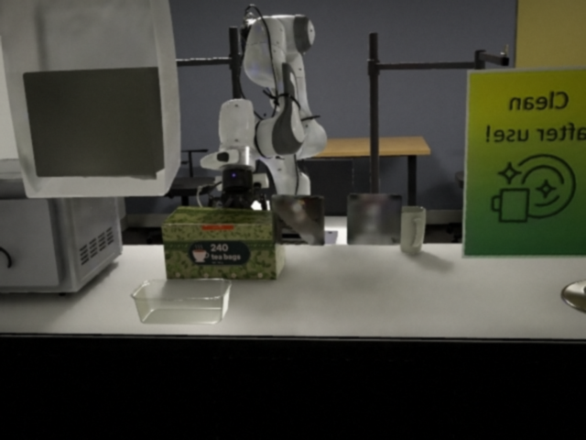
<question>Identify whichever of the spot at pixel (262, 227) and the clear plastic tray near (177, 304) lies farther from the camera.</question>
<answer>spot at pixel (262, 227)</answer>
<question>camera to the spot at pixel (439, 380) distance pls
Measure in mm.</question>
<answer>1106</answer>
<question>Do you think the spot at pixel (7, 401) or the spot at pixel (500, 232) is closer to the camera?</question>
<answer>spot at pixel (500, 232)</answer>
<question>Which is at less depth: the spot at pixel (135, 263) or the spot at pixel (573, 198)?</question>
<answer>spot at pixel (573, 198)</answer>
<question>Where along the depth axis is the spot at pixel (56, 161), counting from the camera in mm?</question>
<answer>1094</answer>
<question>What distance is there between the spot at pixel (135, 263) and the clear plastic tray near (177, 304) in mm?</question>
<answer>437</answer>
